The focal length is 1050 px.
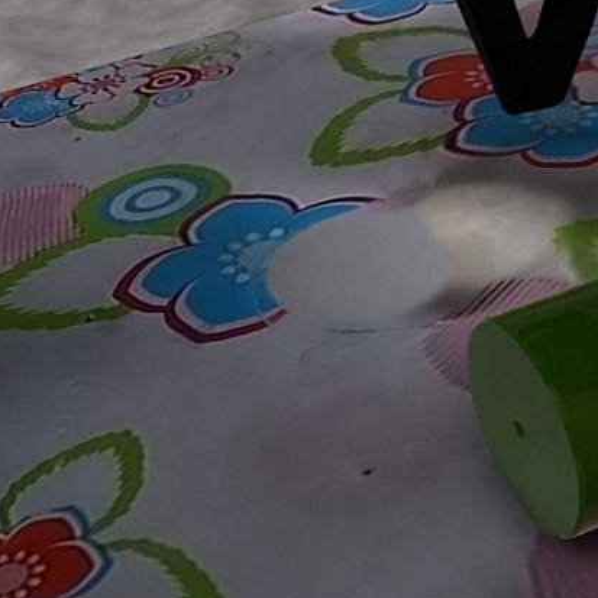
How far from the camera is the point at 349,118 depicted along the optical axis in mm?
435

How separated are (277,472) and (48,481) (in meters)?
0.062

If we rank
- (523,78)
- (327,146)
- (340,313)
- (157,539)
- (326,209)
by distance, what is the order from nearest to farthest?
1. (523,78)
2. (157,539)
3. (340,313)
4. (326,209)
5. (327,146)

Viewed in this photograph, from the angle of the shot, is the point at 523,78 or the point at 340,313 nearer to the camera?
the point at 523,78

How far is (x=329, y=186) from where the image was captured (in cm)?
38.9

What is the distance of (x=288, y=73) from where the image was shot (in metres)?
0.485

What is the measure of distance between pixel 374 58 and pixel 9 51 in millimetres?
910

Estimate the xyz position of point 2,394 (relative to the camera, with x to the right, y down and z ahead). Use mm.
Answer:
(-89, 29, 313)

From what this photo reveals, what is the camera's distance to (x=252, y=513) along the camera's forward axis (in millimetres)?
255

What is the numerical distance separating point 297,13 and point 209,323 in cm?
27.2

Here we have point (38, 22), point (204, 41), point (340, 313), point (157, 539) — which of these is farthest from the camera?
point (38, 22)

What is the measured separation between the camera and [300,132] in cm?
43.1

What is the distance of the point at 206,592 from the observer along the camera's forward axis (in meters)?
0.236

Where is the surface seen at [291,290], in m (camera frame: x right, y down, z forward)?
(-0.002, -0.003, 0.335)

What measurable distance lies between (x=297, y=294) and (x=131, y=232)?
8.3 centimetres

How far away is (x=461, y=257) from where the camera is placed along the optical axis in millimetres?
335

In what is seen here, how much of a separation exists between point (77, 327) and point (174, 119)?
153 millimetres

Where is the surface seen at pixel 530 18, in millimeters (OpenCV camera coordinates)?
(108, -130, 494)

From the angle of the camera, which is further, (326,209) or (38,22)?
(38,22)

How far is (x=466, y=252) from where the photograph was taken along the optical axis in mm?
337

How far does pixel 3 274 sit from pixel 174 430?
0.394 feet

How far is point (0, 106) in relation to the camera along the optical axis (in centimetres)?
50.7

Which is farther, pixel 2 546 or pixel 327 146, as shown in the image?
pixel 327 146
